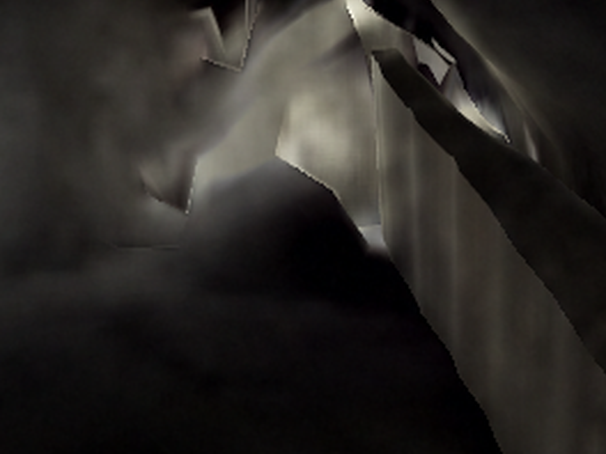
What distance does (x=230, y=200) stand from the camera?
19.2 centimetres

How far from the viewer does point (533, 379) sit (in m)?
0.13

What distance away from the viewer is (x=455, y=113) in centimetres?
15.4

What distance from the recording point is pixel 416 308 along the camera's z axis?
0.18m

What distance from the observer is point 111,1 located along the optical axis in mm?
201

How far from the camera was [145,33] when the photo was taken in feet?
0.67

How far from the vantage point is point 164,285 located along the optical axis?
0.19 meters

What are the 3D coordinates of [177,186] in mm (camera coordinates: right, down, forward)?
(-30, -10, 205)

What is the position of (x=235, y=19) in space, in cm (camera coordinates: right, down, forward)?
(-1.7, -5.0, 20.8)

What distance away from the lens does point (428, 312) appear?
0.17 metres

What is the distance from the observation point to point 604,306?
0.367 feet
